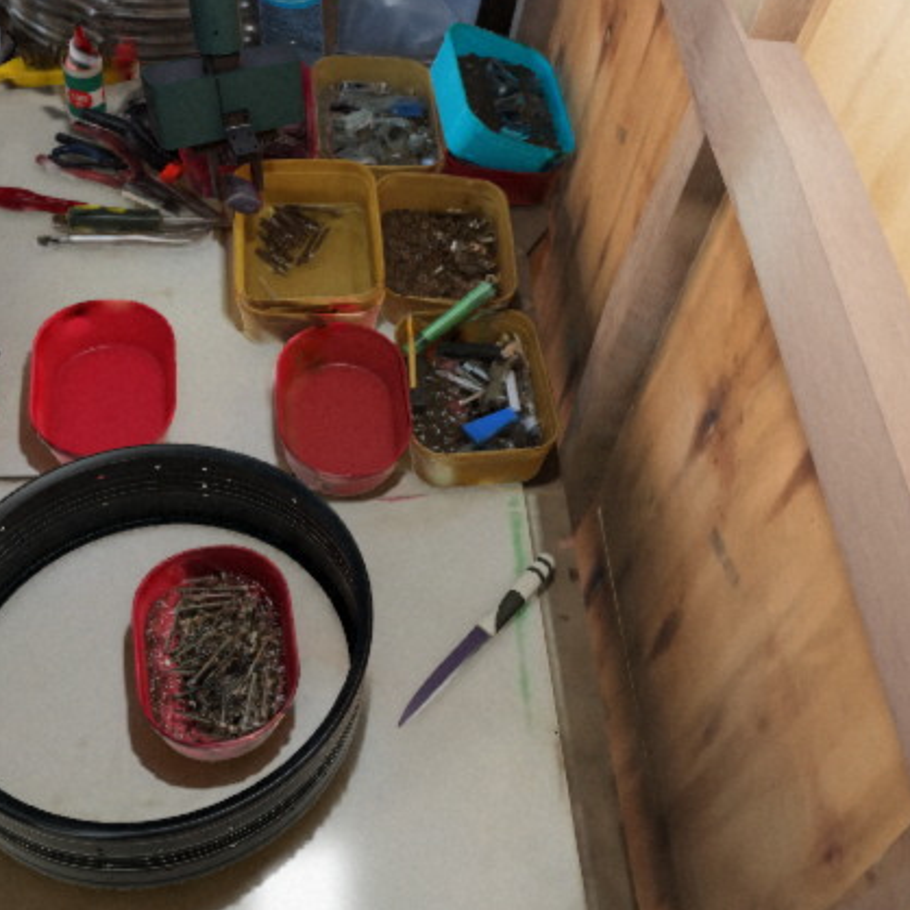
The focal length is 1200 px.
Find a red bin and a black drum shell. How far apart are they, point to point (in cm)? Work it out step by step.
Red bin: at (155, 580), depth ≈ 109.6 cm
Black drum shell: at (266, 810), depth ≈ 95.8 cm
Offset in the image plane ≈ 21.4 cm
Depth offset = 109.6 - 95.8 = 13.8 cm
Total distance = sqrt(offset in the image plane^2 + depth offset^2) = sqrt(21.4^2 + 13.8^2) = 25.5 cm
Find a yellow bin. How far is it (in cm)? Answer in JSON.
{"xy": [495, 203], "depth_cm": 149.8}
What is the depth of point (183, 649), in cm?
108.2
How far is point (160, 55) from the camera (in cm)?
156.1
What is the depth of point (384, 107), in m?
1.564
